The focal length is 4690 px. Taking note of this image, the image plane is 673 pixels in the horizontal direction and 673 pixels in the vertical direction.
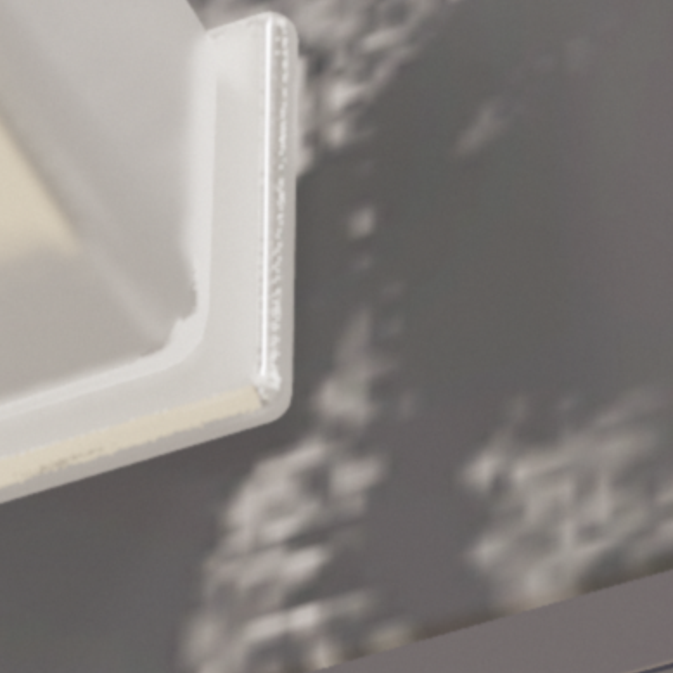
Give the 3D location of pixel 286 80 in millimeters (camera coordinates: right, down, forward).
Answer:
(-4, -22, 410)

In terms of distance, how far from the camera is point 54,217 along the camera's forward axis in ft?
1.23

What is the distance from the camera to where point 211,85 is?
40.6cm

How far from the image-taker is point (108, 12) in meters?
0.39

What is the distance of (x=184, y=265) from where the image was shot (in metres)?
0.39

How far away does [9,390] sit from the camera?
389mm

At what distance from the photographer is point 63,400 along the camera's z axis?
392 mm

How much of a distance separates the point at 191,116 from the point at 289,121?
0.040ft

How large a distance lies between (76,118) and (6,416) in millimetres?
32

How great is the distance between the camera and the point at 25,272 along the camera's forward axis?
37.9cm

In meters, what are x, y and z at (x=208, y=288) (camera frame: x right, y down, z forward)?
(-0.011, -0.004, 0.390)

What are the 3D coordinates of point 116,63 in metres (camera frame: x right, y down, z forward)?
(-0.018, -0.022, 0.384)

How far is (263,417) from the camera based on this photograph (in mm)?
385

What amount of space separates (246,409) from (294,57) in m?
0.04

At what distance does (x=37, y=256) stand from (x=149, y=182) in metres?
0.01

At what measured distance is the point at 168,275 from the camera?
0.38 m
